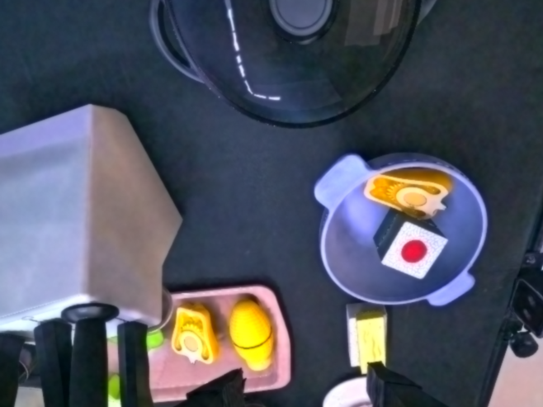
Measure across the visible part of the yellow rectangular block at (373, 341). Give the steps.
Real size ≈ 2.5 cm
Opposite edges: (358, 343), (384, 340)
Size in the image = √((384 - 358)² + (343 - 340)²) = 26 px
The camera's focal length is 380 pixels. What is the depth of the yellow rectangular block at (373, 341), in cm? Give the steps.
Depth = focal length · real size / size in the image = 380 · 2.5 / 26 = 36.5 cm
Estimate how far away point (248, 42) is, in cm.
17.8
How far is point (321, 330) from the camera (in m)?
0.393
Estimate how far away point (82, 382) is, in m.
0.171
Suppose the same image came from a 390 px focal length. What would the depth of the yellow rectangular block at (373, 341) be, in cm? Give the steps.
Depth = focal length · real size / size in the image = 390 · 2.5 / 26 = 37.5 cm
